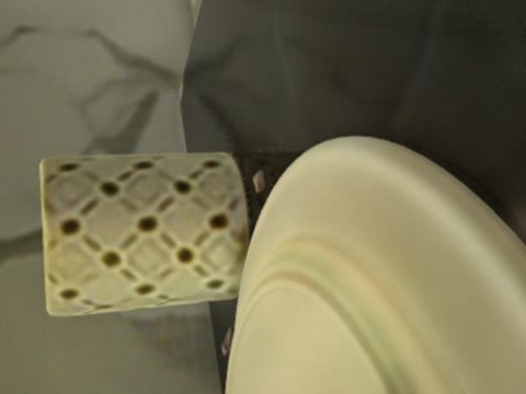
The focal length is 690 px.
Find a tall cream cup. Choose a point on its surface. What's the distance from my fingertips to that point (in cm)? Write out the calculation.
Where the fingertips would meet: at (316, 253), depth ~ 9.3 cm
Tall cream cup: at (112, 261), depth ~ 31.5 cm
Forward = object depth - fingertip depth = 31.5 - 9.3 = 22.2 cm
Right of the fingertips ~ -9.5 cm
Down from the fingertips ~ 2.2 cm
Total distance = sqrt(forward**2 + right**2 + down**2) = sqrt(22.2**2 + (-9.5)**2 + 2.2**2) = 24.2 cm
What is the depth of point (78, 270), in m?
0.31
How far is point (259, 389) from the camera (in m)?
0.27
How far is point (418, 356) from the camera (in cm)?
16.0
